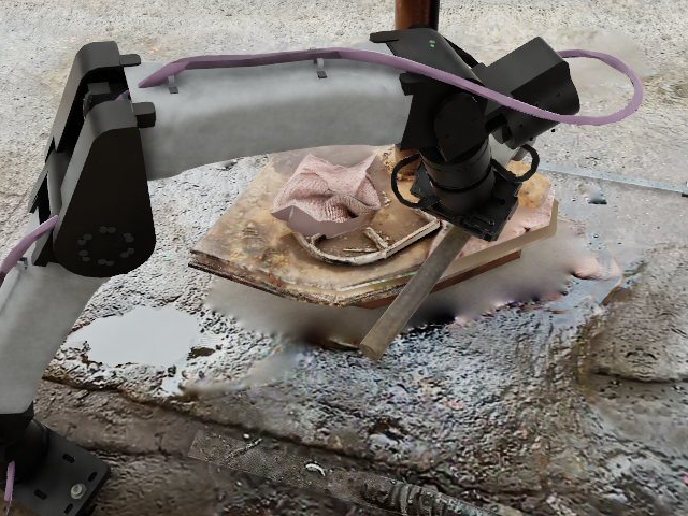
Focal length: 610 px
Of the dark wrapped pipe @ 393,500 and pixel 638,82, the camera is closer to pixel 638,82.
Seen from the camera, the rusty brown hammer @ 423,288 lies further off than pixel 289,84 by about 21.1 cm.
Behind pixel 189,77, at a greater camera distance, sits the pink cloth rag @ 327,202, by 29.0 cm.
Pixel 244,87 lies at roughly 37.8 cm from the camera.
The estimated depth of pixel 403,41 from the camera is 43.4 cm.
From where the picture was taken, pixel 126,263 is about 41.1 cm away.
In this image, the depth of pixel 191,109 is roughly 36.2 cm.
